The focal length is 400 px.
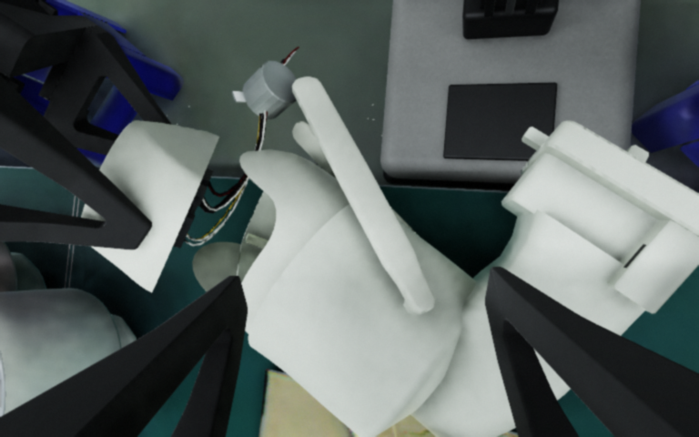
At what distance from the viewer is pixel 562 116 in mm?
749

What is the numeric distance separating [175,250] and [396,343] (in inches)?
8.23

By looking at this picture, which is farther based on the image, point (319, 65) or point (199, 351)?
point (319, 65)

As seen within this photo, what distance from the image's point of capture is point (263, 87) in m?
0.20

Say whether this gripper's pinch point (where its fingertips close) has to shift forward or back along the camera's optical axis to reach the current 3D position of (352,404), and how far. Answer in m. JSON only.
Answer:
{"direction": "forward", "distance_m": 0.046}

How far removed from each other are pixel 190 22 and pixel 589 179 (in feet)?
4.47

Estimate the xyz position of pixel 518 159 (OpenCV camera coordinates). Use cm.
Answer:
(32.4, -11.3, 76.3)

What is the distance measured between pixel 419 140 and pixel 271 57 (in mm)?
573

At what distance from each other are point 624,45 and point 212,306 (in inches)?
35.09

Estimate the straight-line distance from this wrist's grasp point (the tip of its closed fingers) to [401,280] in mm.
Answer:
40

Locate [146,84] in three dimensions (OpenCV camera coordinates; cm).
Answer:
(-57.9, -38.4, 113.7)

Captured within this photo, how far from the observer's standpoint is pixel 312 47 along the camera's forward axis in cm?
110.9

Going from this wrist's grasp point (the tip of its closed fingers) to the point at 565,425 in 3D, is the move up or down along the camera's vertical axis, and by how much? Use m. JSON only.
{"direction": "down", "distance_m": 0.027}

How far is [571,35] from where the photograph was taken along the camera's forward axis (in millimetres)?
749

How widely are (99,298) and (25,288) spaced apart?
53mm

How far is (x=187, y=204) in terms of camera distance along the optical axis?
164 mm

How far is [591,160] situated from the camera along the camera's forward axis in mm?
135

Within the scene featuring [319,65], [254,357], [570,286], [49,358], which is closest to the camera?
[570,286]

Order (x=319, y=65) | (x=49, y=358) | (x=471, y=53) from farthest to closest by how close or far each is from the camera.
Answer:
(x=319, y=65) > (x=471, y=53) > (x=49, y=358)

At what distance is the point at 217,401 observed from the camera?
0.10 m

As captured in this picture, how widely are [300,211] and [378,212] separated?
0.04 m

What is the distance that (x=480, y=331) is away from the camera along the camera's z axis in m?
0.16

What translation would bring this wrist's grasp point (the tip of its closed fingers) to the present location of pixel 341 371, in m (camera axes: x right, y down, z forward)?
(-0.007, 0.042, 0.044)

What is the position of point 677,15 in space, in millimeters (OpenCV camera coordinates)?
(714, -442, 866)

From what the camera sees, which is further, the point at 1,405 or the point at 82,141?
the point at 82,141

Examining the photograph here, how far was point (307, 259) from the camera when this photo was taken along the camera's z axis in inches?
6.49

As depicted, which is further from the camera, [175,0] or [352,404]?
[175,0]
